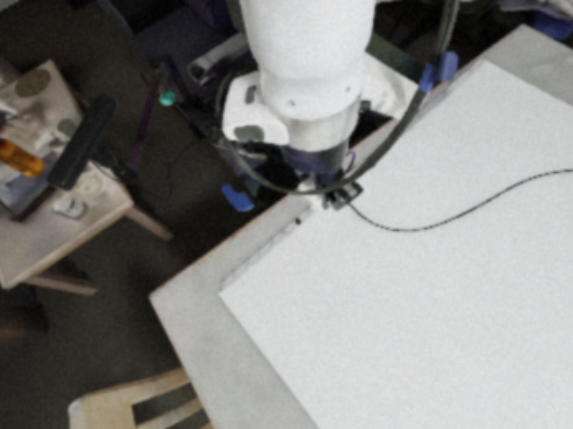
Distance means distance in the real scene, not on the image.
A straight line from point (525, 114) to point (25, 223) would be 167 cm long.
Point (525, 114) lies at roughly 73 cm from the camera.
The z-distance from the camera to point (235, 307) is 63 cm.
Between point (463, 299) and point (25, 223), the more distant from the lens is point (25, 223).
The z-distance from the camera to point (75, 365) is 135 cm.
